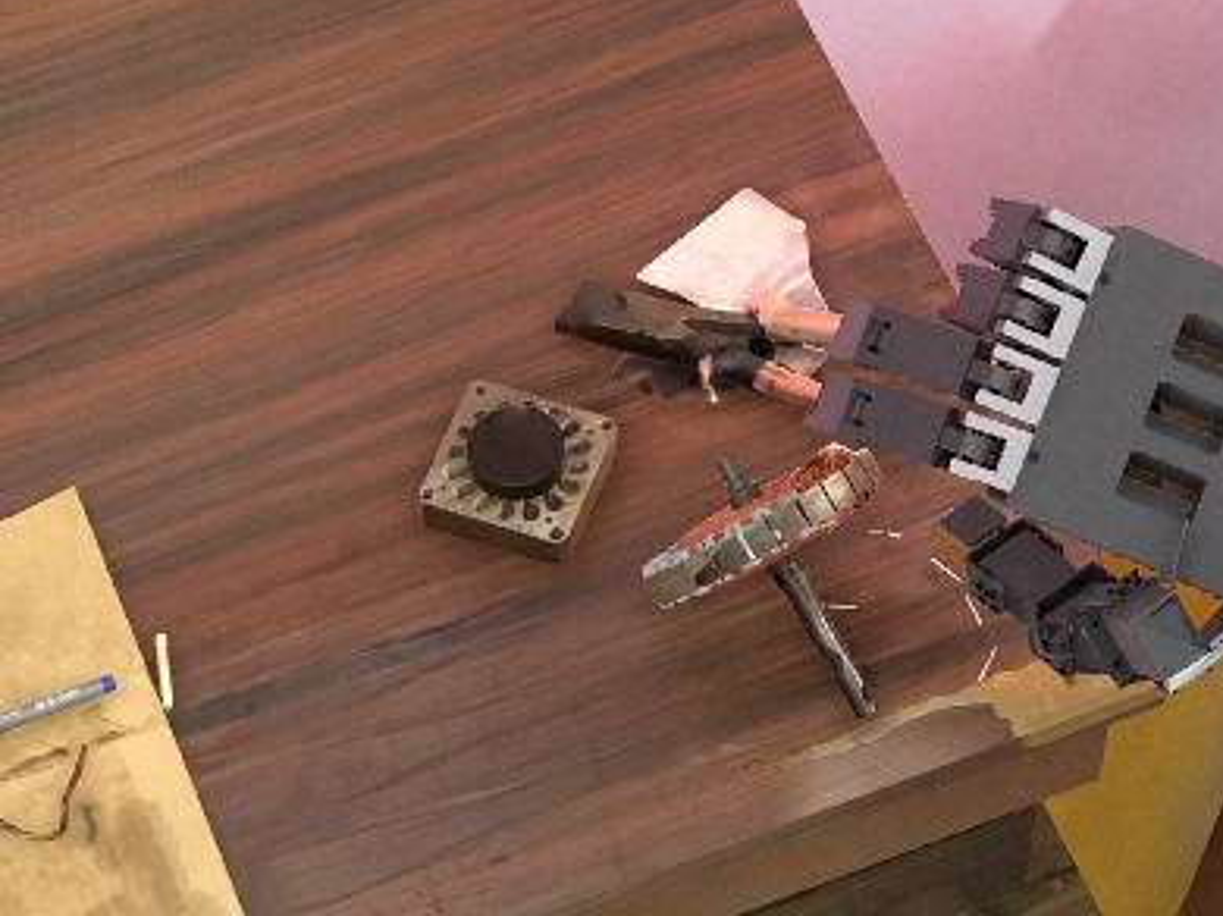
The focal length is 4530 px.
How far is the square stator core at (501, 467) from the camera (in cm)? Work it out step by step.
Actual size: about 7.9 cm
Edges: (439, 448), (595, 496)
Size in the image = sqrt((595 - 439)^2 + (496 - 448)^2) = 163 px
Depth = focal length * actual size / size in the image = 4530 * 7.9 / 163 = 219.6 cm
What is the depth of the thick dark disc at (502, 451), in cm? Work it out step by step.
Actual size: about 4.5 cm
Edges: (468, 451), (563, 451)
Size in the image = 563 - 468 = 95 px
Depth = focal length * actual size / size in the image = 4530 * 4.5 / 95 = 214.6 cm
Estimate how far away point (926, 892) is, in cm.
223.4
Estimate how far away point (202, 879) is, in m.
2.053
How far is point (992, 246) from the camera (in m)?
1.863
